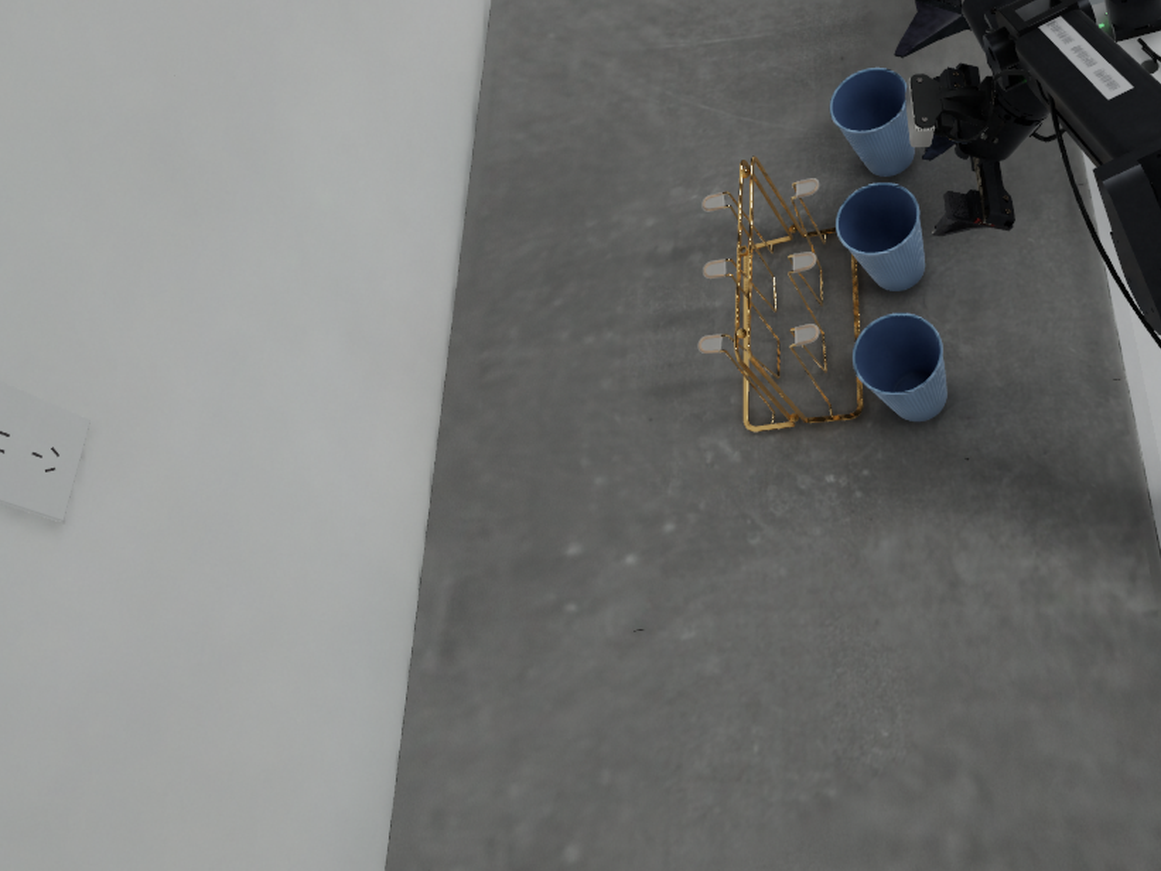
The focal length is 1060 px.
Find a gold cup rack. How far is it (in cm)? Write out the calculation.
Position in the image: (710, 201)
Opposite edges: (744, 159), (790, 426)
Size in pixels = √((790 − 744)² + (426 − 159)²) = 271 px
Real size ≈ 27.8 cm
Distance = focal length × real size / size in pixels = 1060 × 27.8 / 271 = 108.7 cm
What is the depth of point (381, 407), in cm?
122.4
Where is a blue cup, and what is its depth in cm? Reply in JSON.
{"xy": [915, 379], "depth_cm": 108.1}
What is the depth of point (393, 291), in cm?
128.9
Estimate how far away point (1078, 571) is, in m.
0.945
